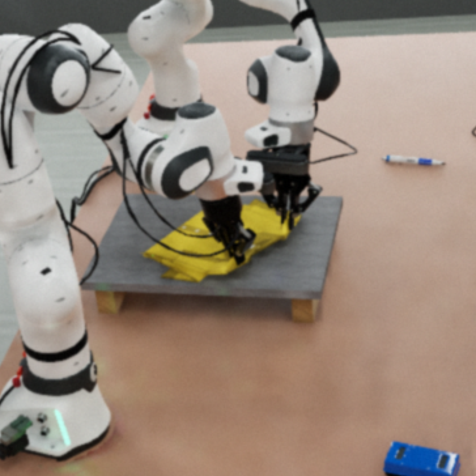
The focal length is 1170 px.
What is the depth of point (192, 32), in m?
2.763
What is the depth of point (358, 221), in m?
2.567
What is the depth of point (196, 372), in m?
2.209
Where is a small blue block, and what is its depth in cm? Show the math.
Location: (437, 471)
Opposite edges: (386, 458), (457, 472)
Size in the image = √((457 - 386)² + (472 - 458)²) = 72 px
Physical size ≈ 11.1 cm
Depth = focal length · physical size / size in the image = 1170 · 11.1 / 72 = 180.4 cm
